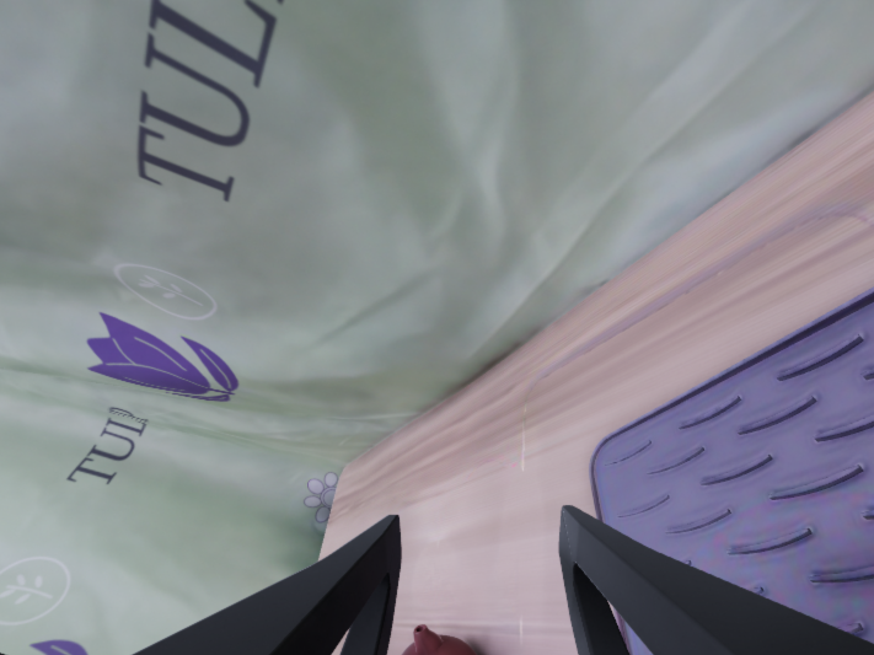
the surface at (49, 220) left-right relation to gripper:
left
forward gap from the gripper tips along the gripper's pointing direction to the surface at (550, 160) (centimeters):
19
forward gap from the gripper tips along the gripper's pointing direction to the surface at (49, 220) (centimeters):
19
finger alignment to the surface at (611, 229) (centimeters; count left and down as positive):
-10, -9
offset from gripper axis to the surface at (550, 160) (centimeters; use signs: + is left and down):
-5, -13
